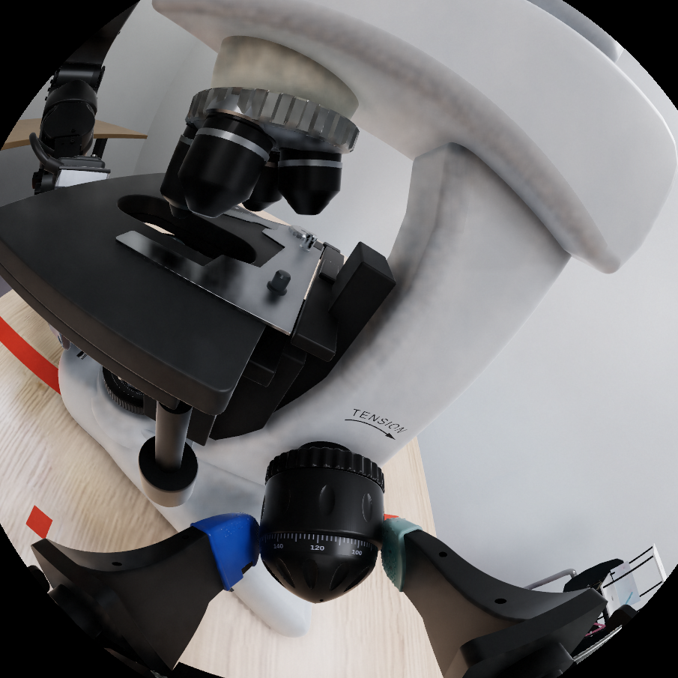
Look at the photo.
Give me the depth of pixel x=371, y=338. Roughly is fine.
around 10 cm
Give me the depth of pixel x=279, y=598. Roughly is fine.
around 12 cm
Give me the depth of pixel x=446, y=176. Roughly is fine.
around 7 cm
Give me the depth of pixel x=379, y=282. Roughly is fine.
around 9 cm
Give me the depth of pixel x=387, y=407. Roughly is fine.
around 11 cm
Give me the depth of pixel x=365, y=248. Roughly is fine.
around 11 cm
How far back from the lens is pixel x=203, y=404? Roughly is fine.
around 6 cm
